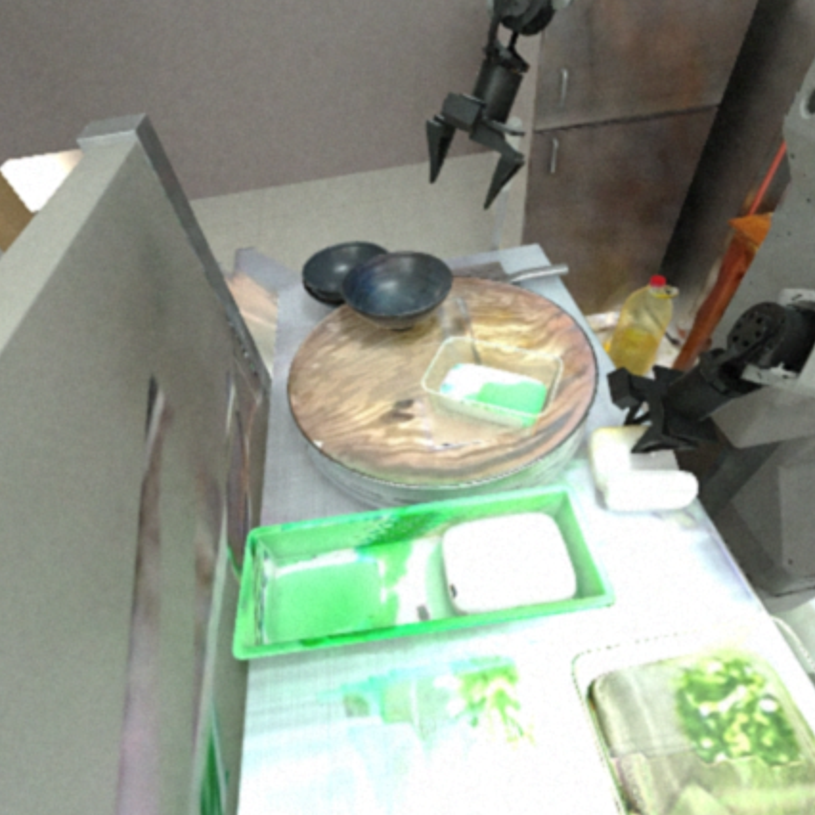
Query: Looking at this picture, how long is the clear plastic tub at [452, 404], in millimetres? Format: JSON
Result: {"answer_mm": 169}
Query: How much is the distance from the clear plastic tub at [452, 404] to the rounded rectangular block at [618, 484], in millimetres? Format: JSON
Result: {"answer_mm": 240}
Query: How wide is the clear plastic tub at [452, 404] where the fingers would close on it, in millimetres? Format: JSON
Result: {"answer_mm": 120}
